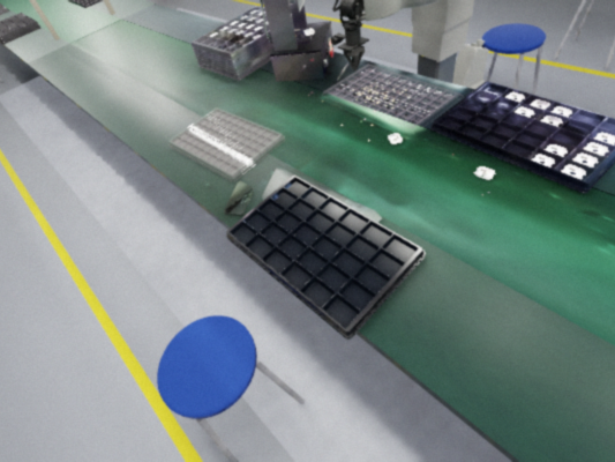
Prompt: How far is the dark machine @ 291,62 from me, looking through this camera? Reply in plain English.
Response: Close to 1.54 metres.

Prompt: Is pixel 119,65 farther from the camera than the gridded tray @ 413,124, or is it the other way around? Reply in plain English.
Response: The farther one is pixel 119,65.

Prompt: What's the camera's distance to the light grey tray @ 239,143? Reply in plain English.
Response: It's about 1.33 metres away.

